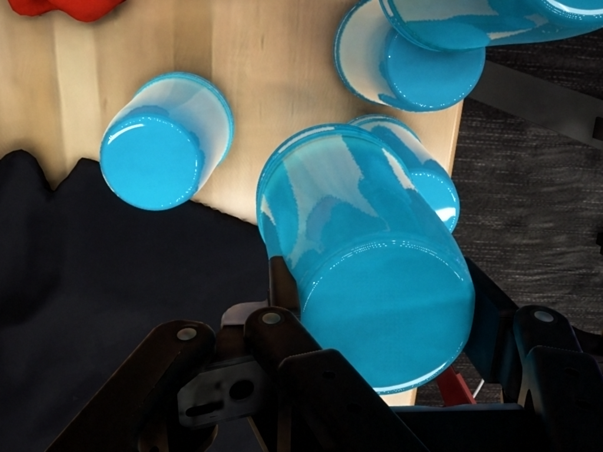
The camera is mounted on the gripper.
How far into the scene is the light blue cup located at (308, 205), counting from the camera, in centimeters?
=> about 16.6cm
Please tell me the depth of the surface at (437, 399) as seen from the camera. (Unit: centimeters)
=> about 171.2cm
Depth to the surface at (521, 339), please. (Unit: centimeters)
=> about 11.7cm
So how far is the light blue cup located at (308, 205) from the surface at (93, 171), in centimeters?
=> about 26.5cm
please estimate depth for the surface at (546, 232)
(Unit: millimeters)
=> about 1537mm
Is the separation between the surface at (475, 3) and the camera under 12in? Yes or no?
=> yes
